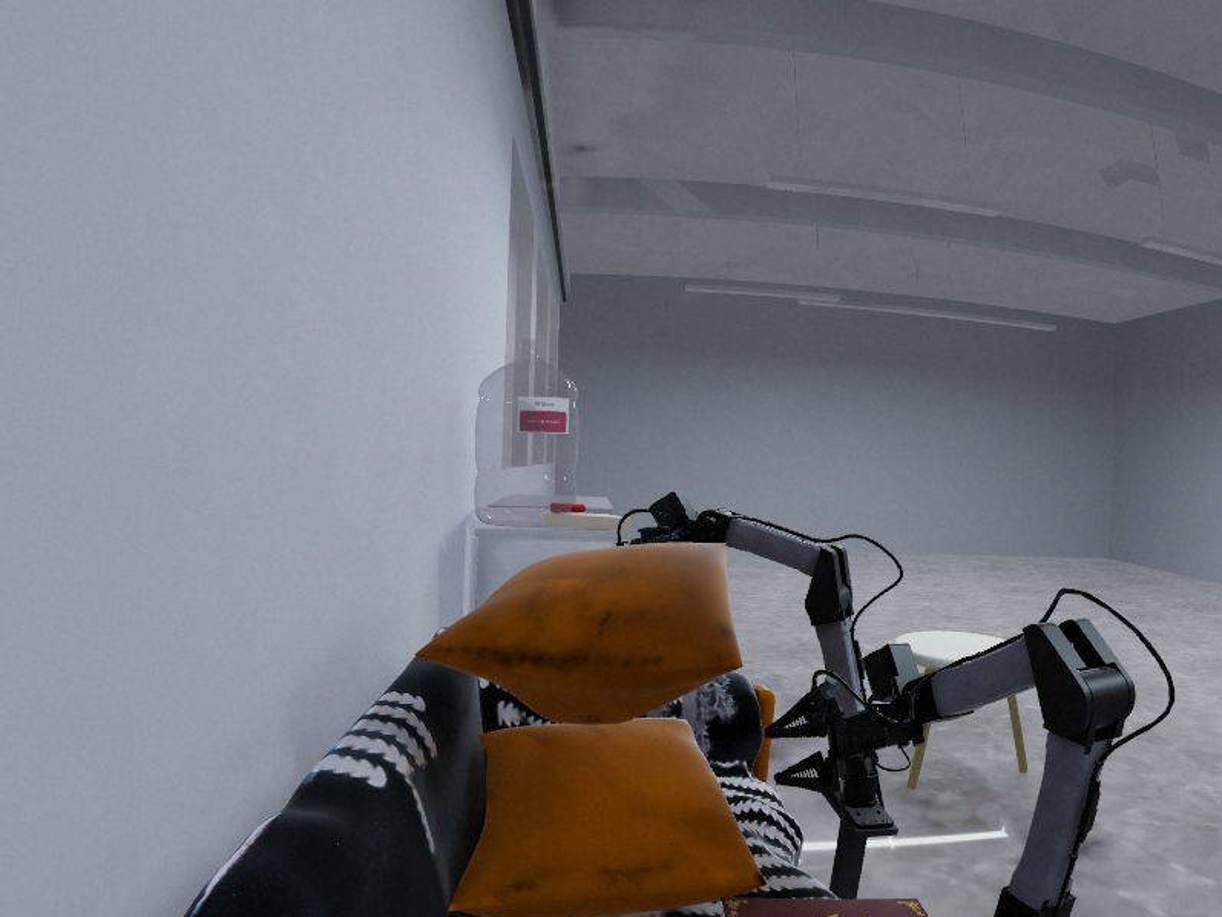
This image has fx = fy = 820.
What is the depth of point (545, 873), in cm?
95.8
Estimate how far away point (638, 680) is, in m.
0.911
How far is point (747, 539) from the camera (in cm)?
141.1
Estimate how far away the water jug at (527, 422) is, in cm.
216.2
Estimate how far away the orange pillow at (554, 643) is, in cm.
100.4
